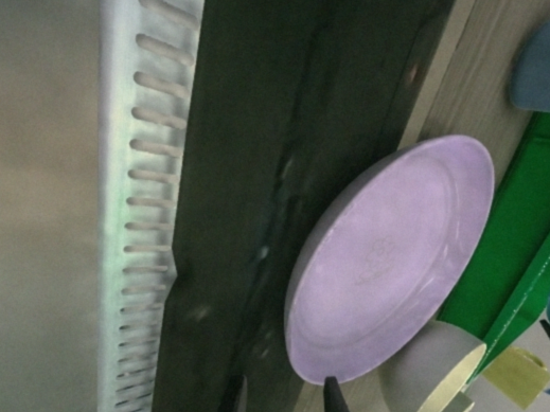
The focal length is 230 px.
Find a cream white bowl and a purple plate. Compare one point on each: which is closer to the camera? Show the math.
Cream white bowl: at (428, 388), depth ~ 19.3 cm
Purple plate: at (351, 269), depth ~ 17.3 cm
Depths: 17.3 < 19.3
Closer to the camera: purple plate
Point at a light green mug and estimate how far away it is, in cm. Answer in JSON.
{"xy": [524, 391], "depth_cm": 40.2}
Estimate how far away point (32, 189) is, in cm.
7.6
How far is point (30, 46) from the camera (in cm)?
6.4
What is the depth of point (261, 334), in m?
0.156
